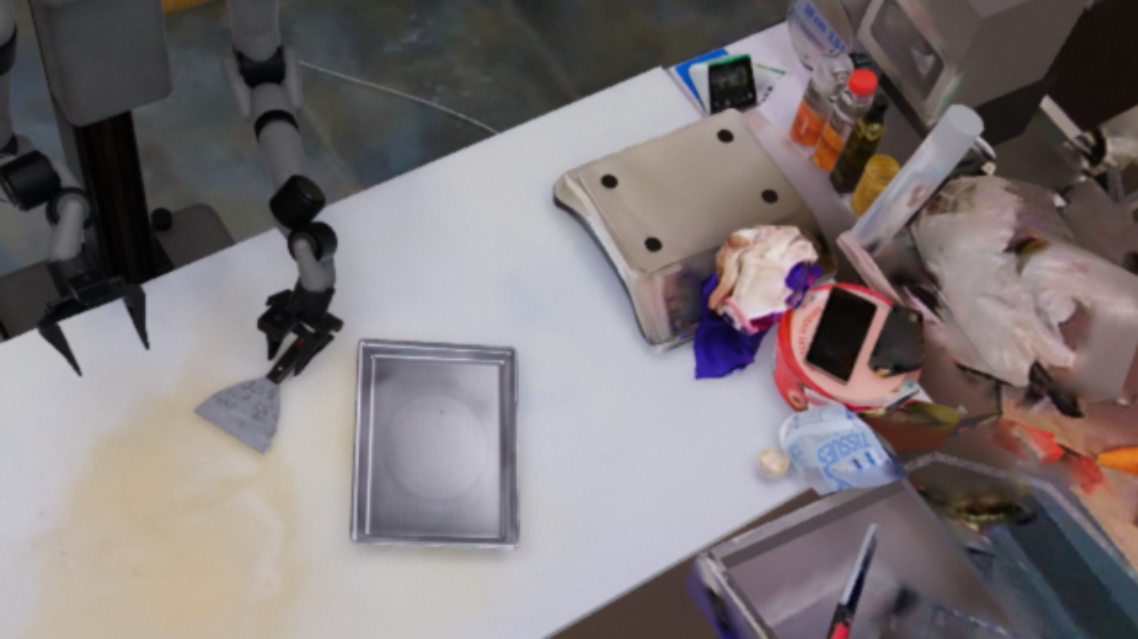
Camera-to-white bags @ <1002, 300> range, in centimetres? Answer in a sentence.
Its depth is about 257 centimetres.
In the actual world, the metal scraper @ <242, 402> is how far from the red capped bottle @ <822, 155>, in centimetres? Answer in a sentence.
I get 108 centimetres.
How long is the white bags @ <1002, 300> at its longest point, in centimetres? Tell me briefly.
44 centimetres end to end.
Which of the red capped bottle @ <822, 155> and the metal scraper @ <242, 402> is at the front, depth-wise? Tell me briefly.
The metal scraper, I think.
teleop here, will the silver metal tray @ <435, 400> fit between the pads at 40 centimetres open?
Yes
From where this photo was taken, how far away is the silver metal tray @ <435, 400>, in centimetres? Tell me briefly.
Close to 237 centimetres.
